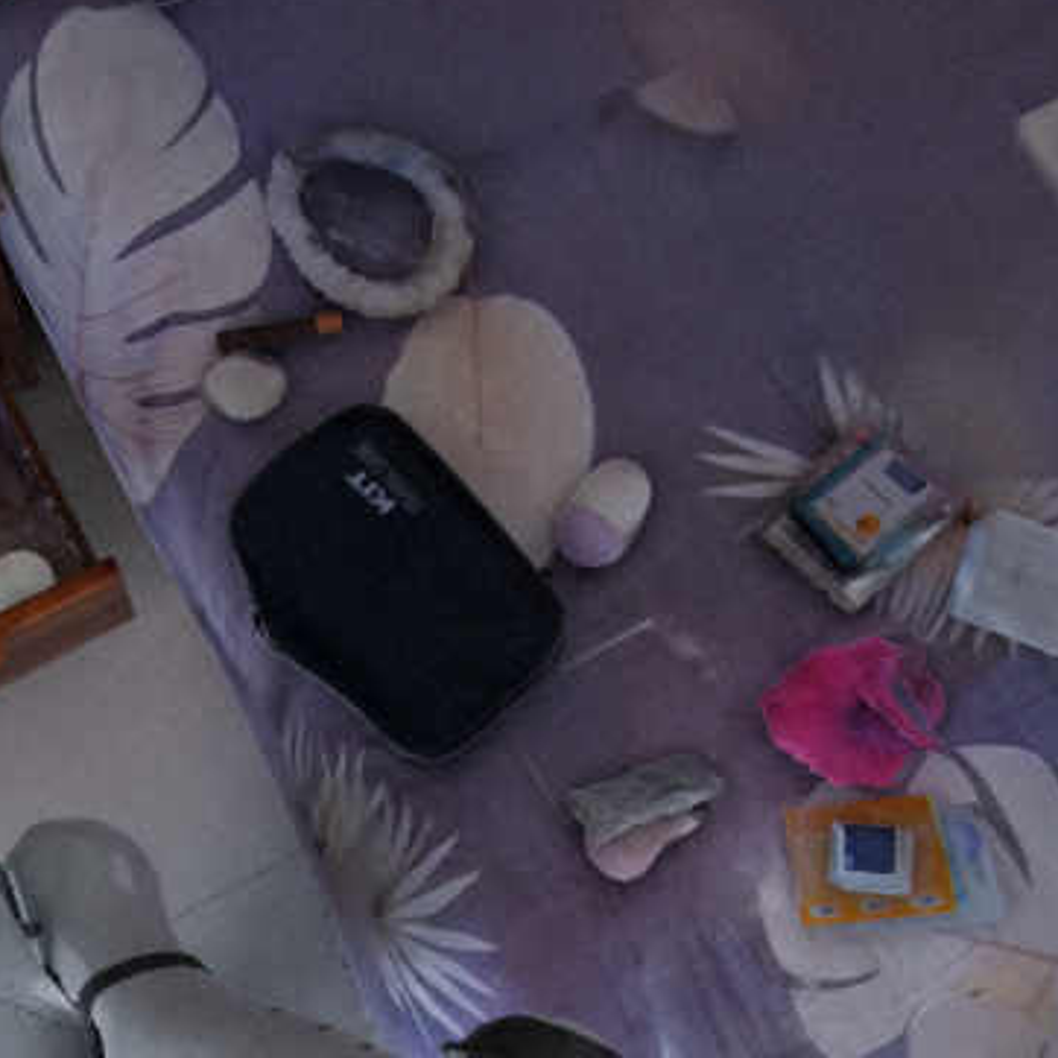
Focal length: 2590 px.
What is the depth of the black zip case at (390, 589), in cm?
202.1
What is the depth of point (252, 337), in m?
2.124
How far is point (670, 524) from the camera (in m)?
2.107
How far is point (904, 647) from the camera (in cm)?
205.7
